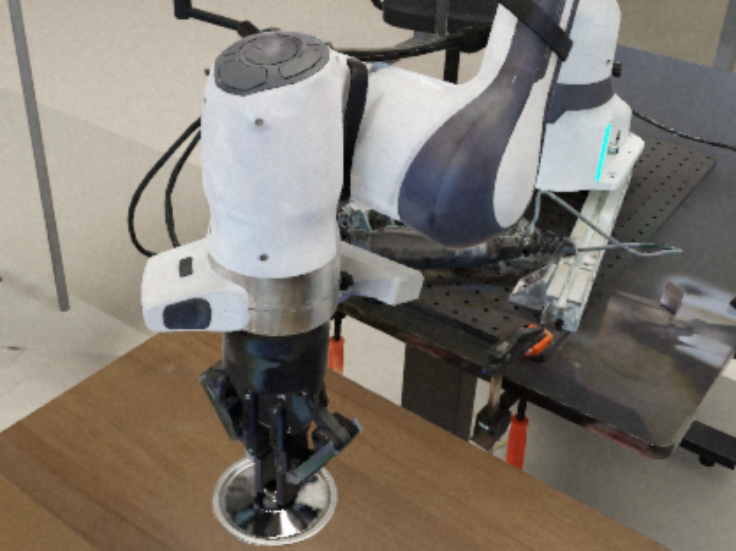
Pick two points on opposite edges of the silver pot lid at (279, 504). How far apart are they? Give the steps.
True size ≈ 9.6 cm
Edge pixels: (213, 495), (334, 512)
Size in pixels = √((334 - 213)² + (512 - 495)²) = 122 px
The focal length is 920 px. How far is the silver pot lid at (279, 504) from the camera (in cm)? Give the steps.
Depth = focal length × true size / size in pixels = 920 × 9.6 / 122 = 72.4 cm
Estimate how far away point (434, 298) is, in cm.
106.5
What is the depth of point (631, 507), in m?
1.85
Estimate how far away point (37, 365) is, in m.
2.18
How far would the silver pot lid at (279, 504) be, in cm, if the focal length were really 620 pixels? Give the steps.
Depth = focal length × true size / size in pixels = 620 × 9.6 / 122 = 48.8 cm
